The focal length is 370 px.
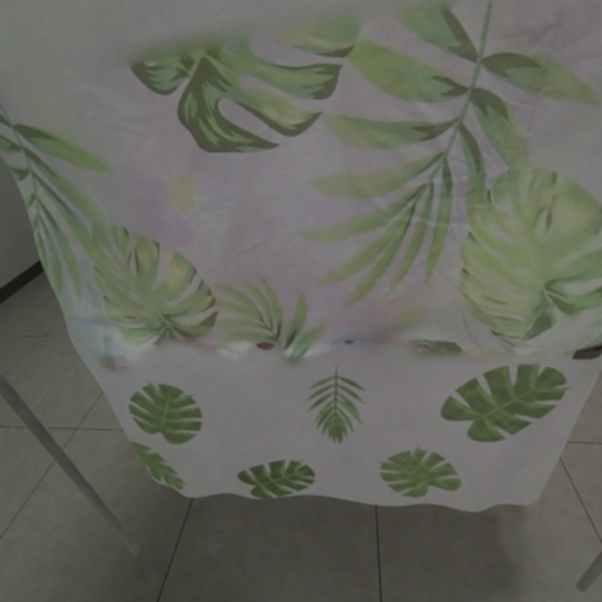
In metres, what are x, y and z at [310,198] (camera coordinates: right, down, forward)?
(0.014, -0.142, 0.515)

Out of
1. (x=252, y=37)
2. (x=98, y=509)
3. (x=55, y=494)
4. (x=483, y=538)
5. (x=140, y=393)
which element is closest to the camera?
(x=252, y=37)

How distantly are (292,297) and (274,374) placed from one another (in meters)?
0.184

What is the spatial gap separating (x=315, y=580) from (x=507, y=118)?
1.154 meters

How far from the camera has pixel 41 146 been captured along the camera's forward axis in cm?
52.0

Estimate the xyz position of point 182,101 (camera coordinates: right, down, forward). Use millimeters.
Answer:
(-154, -262, 489)

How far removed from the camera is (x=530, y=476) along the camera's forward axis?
2.720ft

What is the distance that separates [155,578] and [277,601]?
35.9cm

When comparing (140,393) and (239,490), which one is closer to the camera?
(140,393)

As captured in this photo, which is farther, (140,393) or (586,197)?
(140,393)

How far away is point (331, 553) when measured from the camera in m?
1.068

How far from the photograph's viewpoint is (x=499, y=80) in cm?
44.0

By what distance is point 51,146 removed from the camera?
20.34 inches

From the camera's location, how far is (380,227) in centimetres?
53.2

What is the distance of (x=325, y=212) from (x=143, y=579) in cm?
117.2

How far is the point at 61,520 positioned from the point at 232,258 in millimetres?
1224

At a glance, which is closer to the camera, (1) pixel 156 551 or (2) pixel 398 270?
(2) pixel 398 270

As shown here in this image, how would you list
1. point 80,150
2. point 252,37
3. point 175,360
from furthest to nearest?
1. point 175,360
2. point 80,150
3. point 252,37

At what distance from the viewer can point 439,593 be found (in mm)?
967

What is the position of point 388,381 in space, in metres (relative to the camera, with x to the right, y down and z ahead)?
(0.164, 0.150, 0.699)

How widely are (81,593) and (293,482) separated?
71.5 cm

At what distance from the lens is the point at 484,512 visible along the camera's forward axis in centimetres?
111.3

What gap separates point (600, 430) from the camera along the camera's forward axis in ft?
4.220
